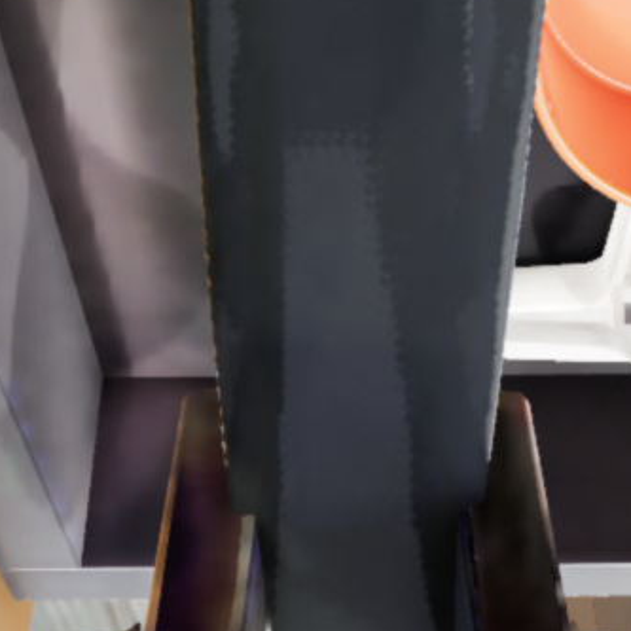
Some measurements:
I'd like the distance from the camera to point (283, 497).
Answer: 4.1in from the camera.
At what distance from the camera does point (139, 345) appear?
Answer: Its depth is about 12.4in.
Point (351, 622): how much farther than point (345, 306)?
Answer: Something like 0.9in.
